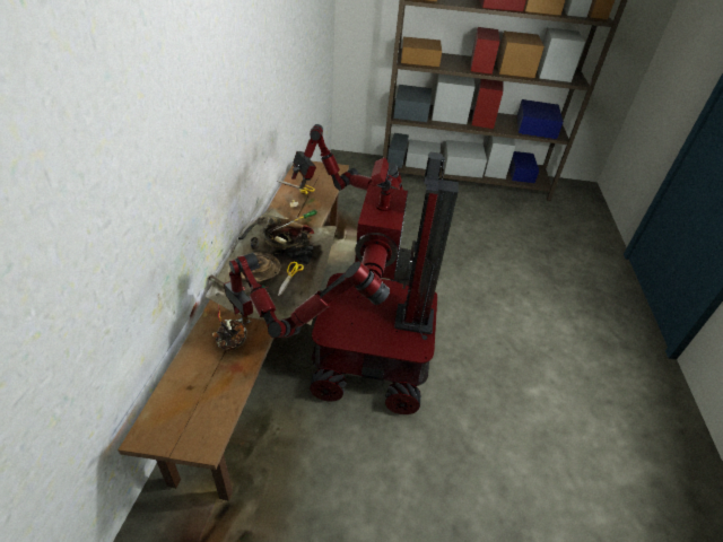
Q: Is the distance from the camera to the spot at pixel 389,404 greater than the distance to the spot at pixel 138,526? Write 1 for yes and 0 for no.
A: 1
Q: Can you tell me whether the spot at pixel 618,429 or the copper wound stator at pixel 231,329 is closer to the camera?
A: the copper wound stator at pixel 231,329
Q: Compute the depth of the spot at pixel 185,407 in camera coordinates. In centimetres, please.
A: 185 cm
